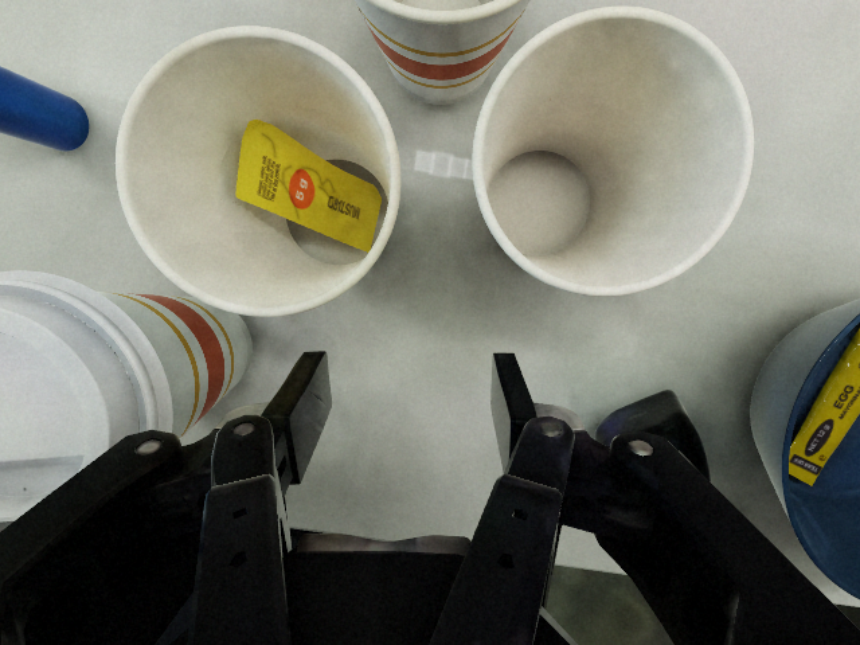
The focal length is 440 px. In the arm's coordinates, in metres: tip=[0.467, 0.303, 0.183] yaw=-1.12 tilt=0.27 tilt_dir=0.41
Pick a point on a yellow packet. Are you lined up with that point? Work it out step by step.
Yellow packet: at (835, 397)
Going straight down, the gripper lands at: (422, 324)
Error right in the picture ≈ 0.243 m
Error up in the picture ≈ -0.042 m
Picture right, in the arm's axes = (cos(yaw), sin(yaw)) = (cos(-1.12), sin(-1.12)) = (0.436, -0.900)
Picture up, in the arm's axes = (-sin(yaw), cos(yaw)) = (0.900, 0.436)
Move = error right × picture right + error up × picture up = 0.243 × (0.436, -0.900) + (-0.042) × (0.900, 0.436) = (0.068, -0.237) m
New position = tip + move = (0.467, 0.303) + (0.068, -0.237) = (0.535, 0.066) m
Distance to move = √(0.068² + (-0.237)²) = 0.247 m
Lined up (within 0.02 m)? 0.247 ≥ 0.02, so no
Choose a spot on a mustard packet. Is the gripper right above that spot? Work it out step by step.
Mustard packet: at (284, 186)
Going straight down, the gripper lands at: (422, 324)
Error right in the picture ≈ -0.061 m
Error up in the picture ≈ 0.072 m
Picture right, in the arm's axes = (cos(yaw), sin(yaw)) = (cos(-1.12), sin(-1.12)) = (0.436, -0.900)
Picture up, in the arm's axes = (-sin(yaw), cos(yaw)) = (0.900, 0.436)
Move = error right × picture right + error up × picture up = -0.061 × (0.436, -0.900) + 0.072 × (0.900, 0.436) = (0.038, 0.086) m
New position = tip + move = (0.467, 0.303) + (0.038, 0.086) = (0.505, 0.389) m
Distance to move = √(0.038² + 0.086²) = 0.094 m
Lined up (within 0.02 m)? 0.094 ≥ 0.02, so no
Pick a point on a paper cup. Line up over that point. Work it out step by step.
Paper cup: at (571, 199)
Going straight down, the gripper lands at: (422, 324)
Error right in the picture ≈ 0.084 m
Error up in the picture ≈ 0.072 m
Picture right, in the arm's axes = (cos(yaw), sin(yaw)) = (cos(-1.12), sin(-1.12)) = (0.436, -0.900)
Picture up, in the arm's axes = (-sin(yaw), cos(yaw)) = (0.900, 0.436)
Move = error right × picture right + error up × picture up = 0.084 × (0.436, -0.900) + 0.072 × (0.900, 0.436) = (0.101, -0.044) m
New position = tip + move = (0.467, 0.303) + (0.101, -0.044) = (0.568, 0.259) m
Distance to move = √(0.101² + (-0.044)²) = 0.110 m
Lined up to begin with (within 0.02 m)? 0.110 ≥ 0.02, so no
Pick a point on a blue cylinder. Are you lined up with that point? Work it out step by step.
Blue cylinder: at (22, 110)
Going straight down, the gripper lands at: (422, 324)
Error right in the picture ≈ -0.185 m
Error up in the picture ≈ 0.107 m
Picture right, in the arm's axes = (cos(yaw), sin(yaw)) = (cos(-1.12), sin(-1.12)) = (0.436, -0.900)
Picture up, in the arm's axes = (-sin(yaw), cos(yaw)) = (0.900, 0.436)
Move = error right × picture right + error up × picture up = -0.185 × (0.436, -0.900) + 0.107 × (0.900, 0.436) = (0.016, 0.213) m
New position = tip + move = (0.467, 0.303) + (0.016, 0.213) = (0.483, 0.516) m
Distance to move = √(0.016² + 0.213²) = 0.214 m
Lined up (within 0.02 m)? 0.214 ≥ 0.02, so no
